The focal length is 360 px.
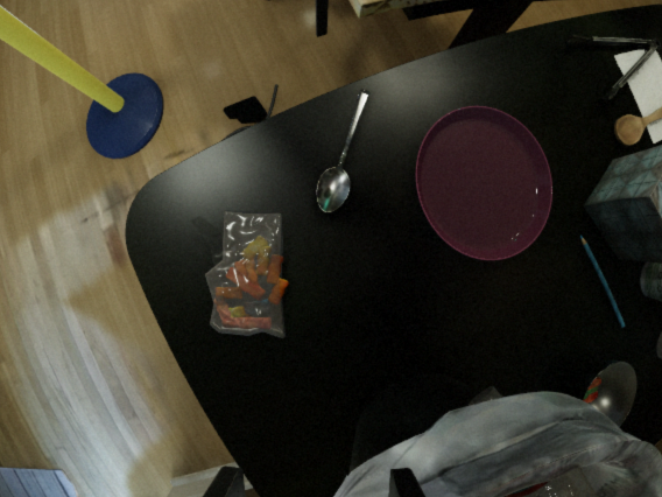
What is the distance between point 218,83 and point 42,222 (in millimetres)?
883

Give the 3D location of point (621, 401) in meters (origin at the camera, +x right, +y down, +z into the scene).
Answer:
(0.436, 0.232, 0.385)

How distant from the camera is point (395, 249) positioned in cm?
41.2

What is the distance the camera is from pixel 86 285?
3.649ft

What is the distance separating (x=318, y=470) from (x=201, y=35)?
1.371m

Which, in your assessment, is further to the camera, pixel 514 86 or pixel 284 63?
pixel 284 63

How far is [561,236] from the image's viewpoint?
16.52 inches

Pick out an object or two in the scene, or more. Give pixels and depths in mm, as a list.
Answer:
- wooden spoon (628,135): 415 mm
- purple plate (471,190): 409 mm
- round bowl (620,397): 389 mm
- patterned tissue box (646,209): 307 mm
- clear plastic packet (237,281): 382 mm

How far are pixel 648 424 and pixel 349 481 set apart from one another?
646 mm

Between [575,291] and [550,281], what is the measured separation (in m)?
0.049

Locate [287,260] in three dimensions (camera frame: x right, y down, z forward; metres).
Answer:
(-0.050, 0.014, 0.408)

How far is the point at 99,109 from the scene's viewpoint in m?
1.072

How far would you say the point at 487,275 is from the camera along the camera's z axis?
41.6cm

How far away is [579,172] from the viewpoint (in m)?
0.420

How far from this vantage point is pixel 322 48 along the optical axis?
113.5cm

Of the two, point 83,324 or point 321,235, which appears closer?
point 321,235

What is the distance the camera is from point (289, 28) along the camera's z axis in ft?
3.708
